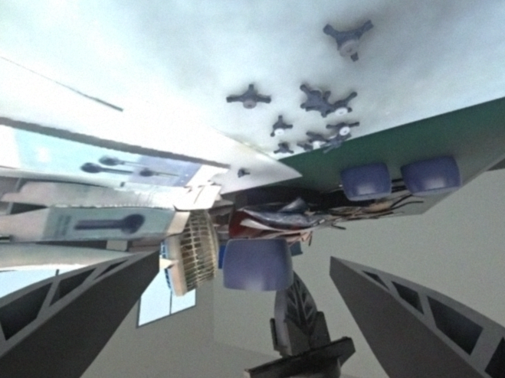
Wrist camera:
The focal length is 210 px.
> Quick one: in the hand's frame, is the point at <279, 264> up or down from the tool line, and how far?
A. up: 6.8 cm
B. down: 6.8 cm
B
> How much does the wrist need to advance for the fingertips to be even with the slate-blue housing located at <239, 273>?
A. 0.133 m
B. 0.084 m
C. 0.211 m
A
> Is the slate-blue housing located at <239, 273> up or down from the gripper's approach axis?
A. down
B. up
A
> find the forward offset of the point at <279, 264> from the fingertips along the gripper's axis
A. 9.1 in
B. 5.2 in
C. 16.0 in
B
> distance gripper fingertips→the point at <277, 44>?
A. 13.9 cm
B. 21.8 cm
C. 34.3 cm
A
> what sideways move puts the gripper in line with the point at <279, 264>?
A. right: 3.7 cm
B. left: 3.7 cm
A
